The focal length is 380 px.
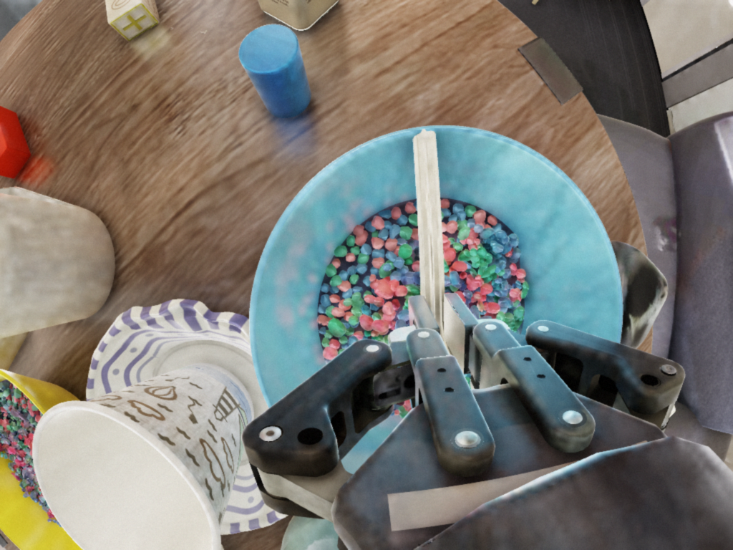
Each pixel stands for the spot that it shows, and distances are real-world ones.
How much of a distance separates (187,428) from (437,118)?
212mm

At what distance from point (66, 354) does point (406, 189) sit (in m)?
0.264

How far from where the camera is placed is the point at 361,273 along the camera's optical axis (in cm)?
19.7

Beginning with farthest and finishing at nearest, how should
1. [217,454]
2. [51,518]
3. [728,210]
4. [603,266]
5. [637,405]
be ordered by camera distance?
1. [728,210]
2. [51,518]
3. [603,266]
4. [217,454]
5. [637,405]

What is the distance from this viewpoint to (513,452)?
72 millimetres

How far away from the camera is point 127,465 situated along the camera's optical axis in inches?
6.10

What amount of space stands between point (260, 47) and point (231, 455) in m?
0.188

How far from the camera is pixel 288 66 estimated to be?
155 millimetres

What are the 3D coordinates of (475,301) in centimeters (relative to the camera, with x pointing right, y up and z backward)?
(6.1, -1.5, -20.4)

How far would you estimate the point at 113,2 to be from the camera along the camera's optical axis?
0.572 ft

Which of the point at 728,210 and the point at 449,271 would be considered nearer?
the point at 449,271

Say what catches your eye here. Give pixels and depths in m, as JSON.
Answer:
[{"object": "blue block", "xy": [291, 95], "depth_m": 0.183}]

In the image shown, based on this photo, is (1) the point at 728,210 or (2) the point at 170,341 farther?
(1) the point at 728,210

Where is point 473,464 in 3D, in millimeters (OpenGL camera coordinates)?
(21, -37, -66)

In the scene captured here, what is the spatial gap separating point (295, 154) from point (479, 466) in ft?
0.639

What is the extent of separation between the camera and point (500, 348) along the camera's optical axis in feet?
0.366

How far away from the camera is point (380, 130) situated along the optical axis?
0.703 ft

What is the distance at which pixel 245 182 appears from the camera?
21.3 centimetres
